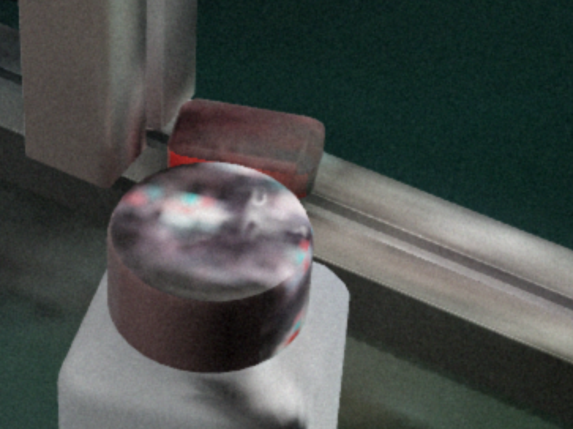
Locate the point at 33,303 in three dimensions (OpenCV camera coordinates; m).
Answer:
(-0.068, 0.024, 0.592)

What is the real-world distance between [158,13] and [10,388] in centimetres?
10.7

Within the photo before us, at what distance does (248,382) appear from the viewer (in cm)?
44.7

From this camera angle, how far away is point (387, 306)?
22.77 inches

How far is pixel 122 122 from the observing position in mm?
586

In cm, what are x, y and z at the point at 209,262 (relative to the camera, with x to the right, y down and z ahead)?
(-1.5, 1.0, 43.6)

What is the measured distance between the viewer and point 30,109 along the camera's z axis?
23.22 inches

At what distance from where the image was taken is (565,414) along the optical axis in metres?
0.570

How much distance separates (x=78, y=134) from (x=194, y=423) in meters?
0.159

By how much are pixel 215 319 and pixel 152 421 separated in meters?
0.030

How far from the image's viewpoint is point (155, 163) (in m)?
0.603

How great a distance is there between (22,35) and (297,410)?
0.552ft

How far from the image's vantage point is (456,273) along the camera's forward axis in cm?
57.8

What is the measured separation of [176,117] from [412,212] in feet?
0.244

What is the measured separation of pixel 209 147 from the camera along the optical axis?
1.935ft

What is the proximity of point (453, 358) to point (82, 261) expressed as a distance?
10.6 centimetres

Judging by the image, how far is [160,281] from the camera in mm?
432

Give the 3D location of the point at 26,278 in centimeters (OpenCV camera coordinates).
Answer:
(-7.1, 1.8, 59.8)
